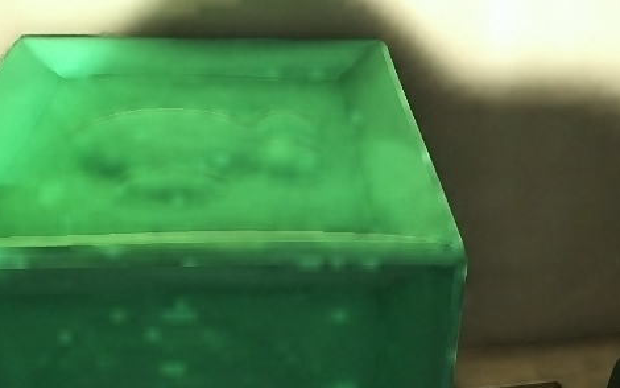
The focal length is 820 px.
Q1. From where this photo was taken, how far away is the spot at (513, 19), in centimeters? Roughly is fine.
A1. 12 cm

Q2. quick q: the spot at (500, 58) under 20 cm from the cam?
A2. Yes

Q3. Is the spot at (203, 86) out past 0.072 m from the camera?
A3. Yes

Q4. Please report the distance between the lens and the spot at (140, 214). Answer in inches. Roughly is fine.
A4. 3 in

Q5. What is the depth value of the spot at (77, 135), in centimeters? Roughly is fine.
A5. 9 cm

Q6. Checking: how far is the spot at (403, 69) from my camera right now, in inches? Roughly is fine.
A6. 5 in

